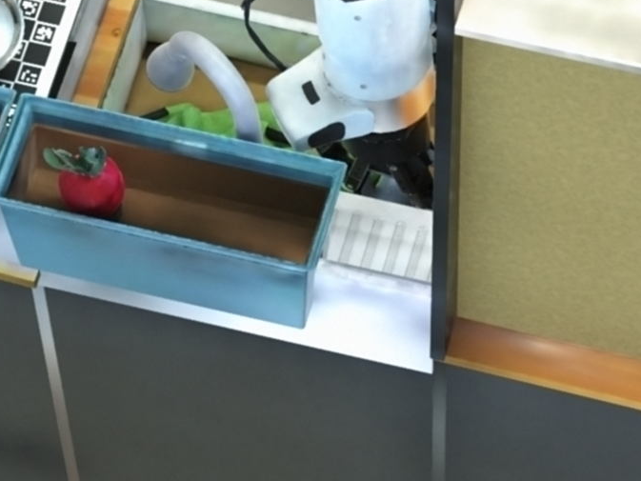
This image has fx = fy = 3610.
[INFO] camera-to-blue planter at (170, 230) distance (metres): 2.80
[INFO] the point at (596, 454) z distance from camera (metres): 2.94
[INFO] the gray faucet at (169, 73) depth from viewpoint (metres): 2.82
